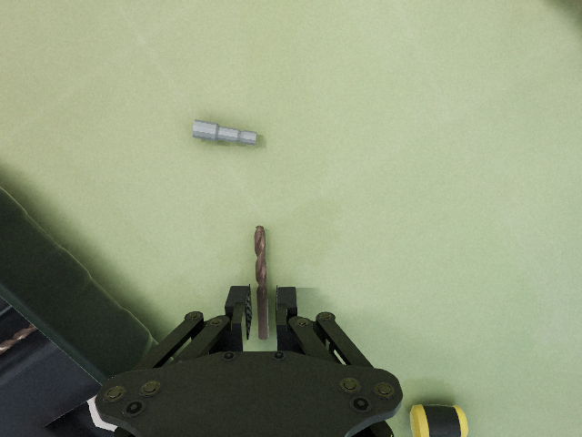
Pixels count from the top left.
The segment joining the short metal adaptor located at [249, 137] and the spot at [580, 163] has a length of 5.6 inches.
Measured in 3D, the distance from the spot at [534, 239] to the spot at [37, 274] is 8.4 inches.
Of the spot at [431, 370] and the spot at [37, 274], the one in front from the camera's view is the spot at [37, 274].
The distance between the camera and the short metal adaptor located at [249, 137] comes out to 6.6 inches.
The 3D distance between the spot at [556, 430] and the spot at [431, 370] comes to 3.5 inches.
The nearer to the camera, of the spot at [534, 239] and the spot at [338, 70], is the spot at [338, 70].
